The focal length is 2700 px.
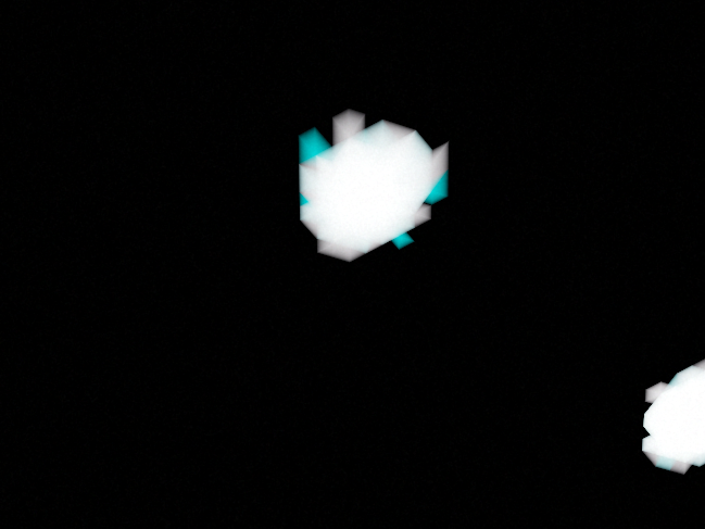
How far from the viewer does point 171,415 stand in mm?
3891

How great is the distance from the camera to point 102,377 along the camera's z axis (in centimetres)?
383.2

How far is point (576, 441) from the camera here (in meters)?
4.069

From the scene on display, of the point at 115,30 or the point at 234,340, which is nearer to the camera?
the point at 115,30

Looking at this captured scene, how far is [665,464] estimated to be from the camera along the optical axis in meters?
4.127

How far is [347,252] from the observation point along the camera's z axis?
12.490ft

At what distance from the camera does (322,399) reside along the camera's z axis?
3.931 metres

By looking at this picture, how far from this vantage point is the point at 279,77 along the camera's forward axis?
143.22 inches

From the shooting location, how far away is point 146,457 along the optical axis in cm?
392.1

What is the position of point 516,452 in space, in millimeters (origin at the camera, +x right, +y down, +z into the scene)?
(246, 282, 4056)

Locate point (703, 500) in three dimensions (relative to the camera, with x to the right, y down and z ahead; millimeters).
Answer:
(542, 364, 4180)

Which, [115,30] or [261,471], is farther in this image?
[261,471]

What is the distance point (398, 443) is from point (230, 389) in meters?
0.281

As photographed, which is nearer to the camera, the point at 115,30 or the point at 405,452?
the point at 115,30

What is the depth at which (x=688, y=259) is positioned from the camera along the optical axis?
3.935 metres

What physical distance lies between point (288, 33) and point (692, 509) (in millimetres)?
1090

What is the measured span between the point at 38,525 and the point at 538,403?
0.757 meters

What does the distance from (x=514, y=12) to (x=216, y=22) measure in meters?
0.409

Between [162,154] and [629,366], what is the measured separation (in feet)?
2.671

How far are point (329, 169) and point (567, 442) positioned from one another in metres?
0.631

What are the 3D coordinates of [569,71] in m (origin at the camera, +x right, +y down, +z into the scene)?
(0.300, -0.267, 3.726)
